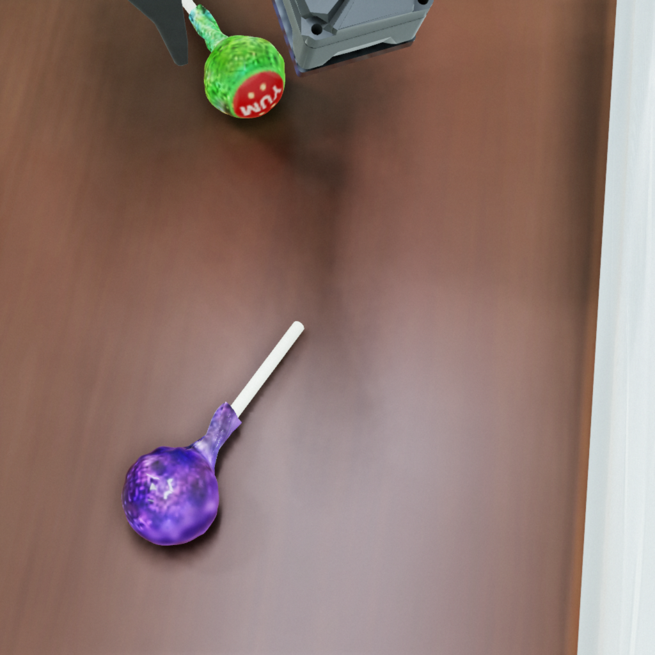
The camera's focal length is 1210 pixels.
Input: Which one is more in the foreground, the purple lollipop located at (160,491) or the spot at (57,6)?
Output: The purple lollipop located at (160,491)
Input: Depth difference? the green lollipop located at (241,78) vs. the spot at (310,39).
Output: 145 millimeters
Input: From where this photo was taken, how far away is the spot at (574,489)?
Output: 337 millimeters
